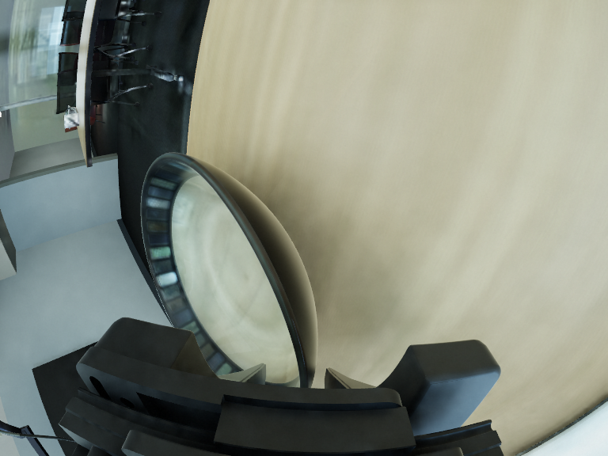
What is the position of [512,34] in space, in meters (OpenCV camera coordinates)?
(0.084, -0.078, 0.066)

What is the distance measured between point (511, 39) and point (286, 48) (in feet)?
0.407

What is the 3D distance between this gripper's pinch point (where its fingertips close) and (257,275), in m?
0.076

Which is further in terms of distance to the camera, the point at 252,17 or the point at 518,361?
the point at 252,17

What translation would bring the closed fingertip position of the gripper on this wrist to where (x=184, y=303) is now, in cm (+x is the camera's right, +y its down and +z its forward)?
(-11.5, -1.0, 10.0)

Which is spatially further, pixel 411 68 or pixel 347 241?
pixel 347 241

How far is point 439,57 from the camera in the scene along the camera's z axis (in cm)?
9.1

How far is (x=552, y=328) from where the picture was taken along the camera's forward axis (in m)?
0.082

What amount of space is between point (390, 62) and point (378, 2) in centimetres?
3.5

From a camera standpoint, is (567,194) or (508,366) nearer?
(567,194)

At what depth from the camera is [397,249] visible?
13.2cm

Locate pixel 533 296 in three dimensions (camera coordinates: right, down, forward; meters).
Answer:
(0.103, 0.031, 0.088)

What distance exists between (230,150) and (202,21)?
1788 mm

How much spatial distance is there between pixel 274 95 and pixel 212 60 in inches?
3.43

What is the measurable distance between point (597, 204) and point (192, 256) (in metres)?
0.290

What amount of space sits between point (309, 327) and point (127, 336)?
3.40 inches

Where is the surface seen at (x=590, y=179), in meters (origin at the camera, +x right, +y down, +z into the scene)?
(0.112, -0.019, 0.062)

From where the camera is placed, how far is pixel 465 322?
11.4 cm

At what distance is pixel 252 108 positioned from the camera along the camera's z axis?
6.78 inches

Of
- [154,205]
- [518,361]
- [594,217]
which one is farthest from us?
[154,205]

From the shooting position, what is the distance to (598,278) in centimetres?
6.4

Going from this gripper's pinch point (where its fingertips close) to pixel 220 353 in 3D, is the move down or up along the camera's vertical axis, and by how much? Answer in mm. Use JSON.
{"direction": "down", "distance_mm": 33}

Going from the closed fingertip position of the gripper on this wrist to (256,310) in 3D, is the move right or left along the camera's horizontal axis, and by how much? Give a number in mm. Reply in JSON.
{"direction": "left", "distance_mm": 33}

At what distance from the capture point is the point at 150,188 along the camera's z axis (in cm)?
18.7

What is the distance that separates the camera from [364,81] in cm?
11.7

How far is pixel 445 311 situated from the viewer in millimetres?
121

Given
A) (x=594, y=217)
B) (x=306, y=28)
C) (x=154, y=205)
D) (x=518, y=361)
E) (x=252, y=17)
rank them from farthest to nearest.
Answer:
1. (x=154, y=205)
2. (x=252, y=17)
3. (x=306, y=28)
4. (x=518, y=361)
5. (x=594, y=217)
